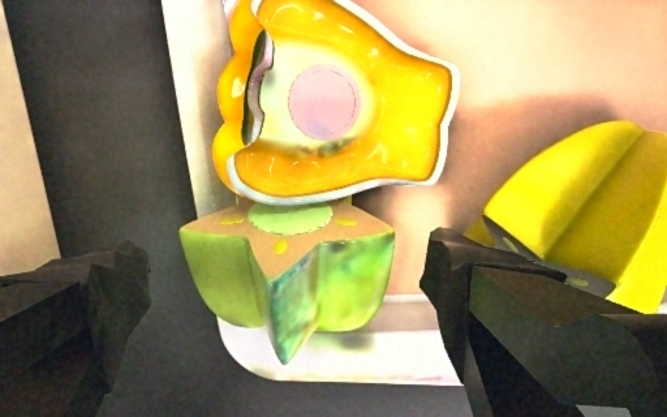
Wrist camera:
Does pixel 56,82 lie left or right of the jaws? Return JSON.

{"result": "left"}

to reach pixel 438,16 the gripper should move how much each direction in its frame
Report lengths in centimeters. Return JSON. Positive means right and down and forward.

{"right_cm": 3.8, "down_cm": -5.5, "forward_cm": 3.2}

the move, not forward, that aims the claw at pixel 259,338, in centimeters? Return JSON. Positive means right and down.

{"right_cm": -0.9, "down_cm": 2.6}

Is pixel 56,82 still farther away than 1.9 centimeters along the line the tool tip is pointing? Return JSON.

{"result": true}

